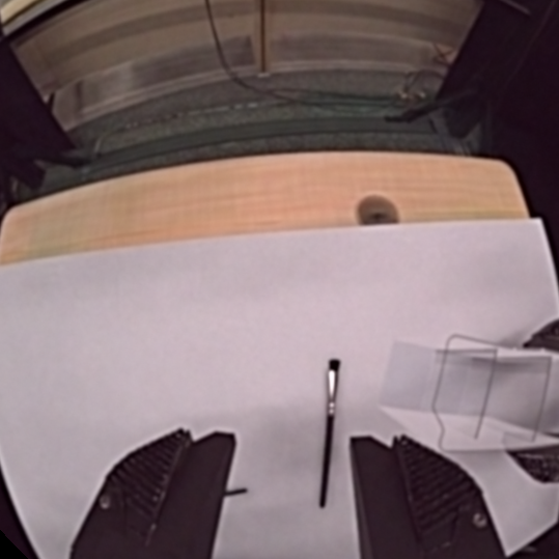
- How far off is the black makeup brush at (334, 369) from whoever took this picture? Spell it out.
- two hundred thirty-one millimetres
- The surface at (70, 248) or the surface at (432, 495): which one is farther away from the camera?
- the surface at (70, 248)
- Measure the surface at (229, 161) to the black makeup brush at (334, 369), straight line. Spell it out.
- two hundred forty-five millimetres
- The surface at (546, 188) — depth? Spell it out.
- seven hundred ninety-eight millimetres
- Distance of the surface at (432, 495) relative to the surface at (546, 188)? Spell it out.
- one thousand four hundred nine millimetres
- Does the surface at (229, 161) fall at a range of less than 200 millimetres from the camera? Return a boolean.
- false
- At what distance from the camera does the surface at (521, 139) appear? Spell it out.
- eight hundred fifty-two millimetres
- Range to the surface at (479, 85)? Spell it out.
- seven hundred thirty-three millimetres
